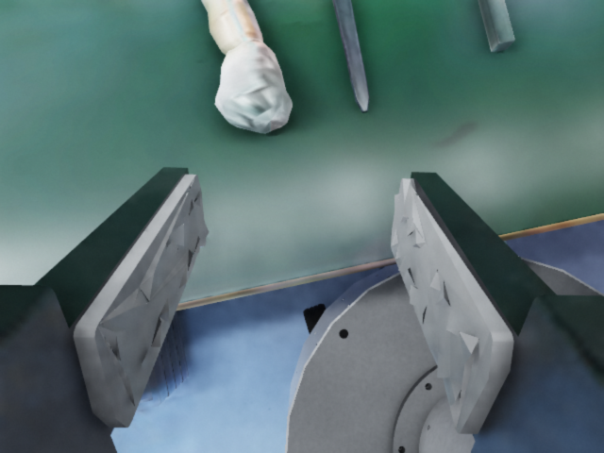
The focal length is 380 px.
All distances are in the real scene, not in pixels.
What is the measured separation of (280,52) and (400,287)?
0.446 meters

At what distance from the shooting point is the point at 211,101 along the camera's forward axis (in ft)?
0.392

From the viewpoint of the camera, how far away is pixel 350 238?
0.115 metres

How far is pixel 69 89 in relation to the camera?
120 mm

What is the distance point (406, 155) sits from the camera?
11.7 cm

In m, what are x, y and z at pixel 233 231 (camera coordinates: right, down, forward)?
(-0.021, 0.002, 0.115)

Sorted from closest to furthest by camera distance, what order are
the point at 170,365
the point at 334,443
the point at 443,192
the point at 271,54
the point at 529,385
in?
1. the point at 529,385
2. the point at 443,192
3. the point at 271,54
4. the point at 334,443
5. the point at 170,365

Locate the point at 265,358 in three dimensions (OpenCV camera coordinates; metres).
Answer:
(-0.080, 0.290, 0.841)

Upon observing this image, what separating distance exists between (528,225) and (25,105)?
160 millimetres

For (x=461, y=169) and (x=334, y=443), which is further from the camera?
(x=334, y=443)

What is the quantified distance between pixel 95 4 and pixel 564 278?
0.601m

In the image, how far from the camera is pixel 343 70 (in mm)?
120

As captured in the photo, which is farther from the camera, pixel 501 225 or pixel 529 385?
pixel 501 225

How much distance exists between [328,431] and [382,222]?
0.474 m

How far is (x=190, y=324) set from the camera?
2.787ft

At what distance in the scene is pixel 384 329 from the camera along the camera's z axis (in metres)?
0.516

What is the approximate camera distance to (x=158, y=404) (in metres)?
0.671
